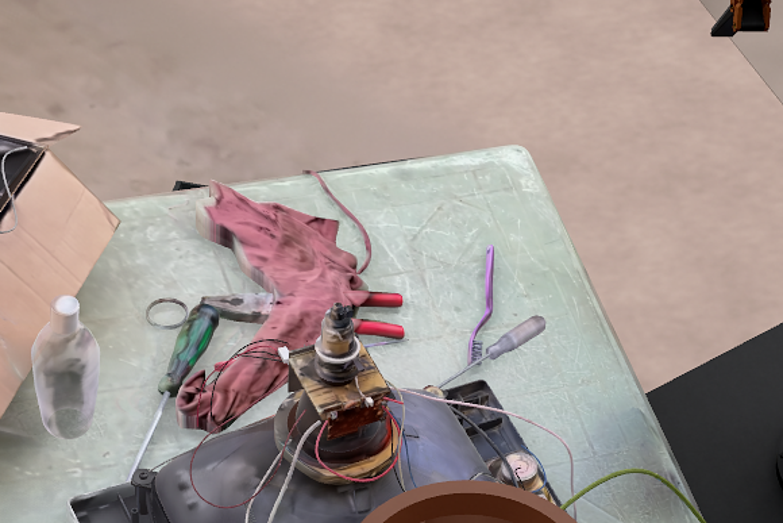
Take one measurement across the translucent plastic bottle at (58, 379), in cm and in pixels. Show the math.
True size ≈ 6.2 cm
Edges: (34, 379), (98, 379)
Size in the image = 98 - 34 = 64 px
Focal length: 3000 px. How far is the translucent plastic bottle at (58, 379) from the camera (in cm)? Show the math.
Distance from the camera = focal length × true size / size in the image = 3000 × 6.2 / 64 = 290.6 cm
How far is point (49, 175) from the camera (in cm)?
303.9
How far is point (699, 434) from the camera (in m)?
3.416
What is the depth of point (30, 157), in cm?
304.8
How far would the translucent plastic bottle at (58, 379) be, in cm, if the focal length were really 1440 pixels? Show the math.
Distance from the camera = focal length × true size / size in the image = 1440 × 6.2 / 64 = 139.5 cm
